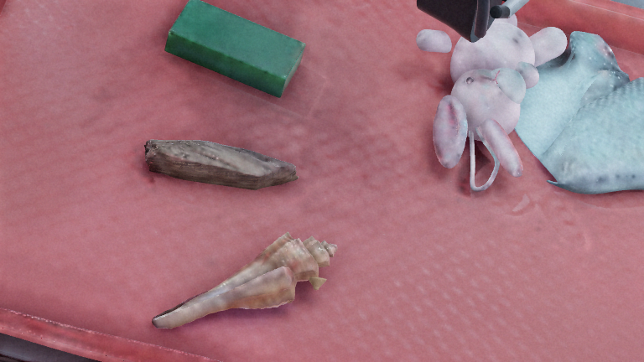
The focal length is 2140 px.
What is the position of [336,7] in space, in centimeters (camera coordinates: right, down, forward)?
(0.7, -8.8, 108.3)

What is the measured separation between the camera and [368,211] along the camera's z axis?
99.6 centimetres

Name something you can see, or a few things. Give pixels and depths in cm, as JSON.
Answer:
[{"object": "green block", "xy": [231, 55], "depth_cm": 102.6}, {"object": "shell", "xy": [276, 269], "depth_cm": 92.0}, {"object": "pink plush bunny", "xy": [497, 57], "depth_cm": 103.3}]

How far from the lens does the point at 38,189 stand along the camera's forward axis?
96.7 cm

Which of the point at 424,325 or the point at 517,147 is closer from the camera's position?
the point at 424,325

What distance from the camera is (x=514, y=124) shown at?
102.7 centimetres

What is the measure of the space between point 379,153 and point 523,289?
9.9 cm

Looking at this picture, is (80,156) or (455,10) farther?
(80,156)

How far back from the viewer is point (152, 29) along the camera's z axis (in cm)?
104.8

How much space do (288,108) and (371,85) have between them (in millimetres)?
48

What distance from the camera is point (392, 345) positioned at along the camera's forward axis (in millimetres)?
946

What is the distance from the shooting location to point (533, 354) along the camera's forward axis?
95.8cm

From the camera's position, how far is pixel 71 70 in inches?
40.14

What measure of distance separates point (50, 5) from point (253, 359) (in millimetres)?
227

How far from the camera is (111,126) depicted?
1001mm

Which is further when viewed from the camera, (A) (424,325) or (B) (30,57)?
(B) (30,57)

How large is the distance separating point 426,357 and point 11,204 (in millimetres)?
198

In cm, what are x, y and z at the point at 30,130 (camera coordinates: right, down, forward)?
(-13.5, -2.3, 99.0)
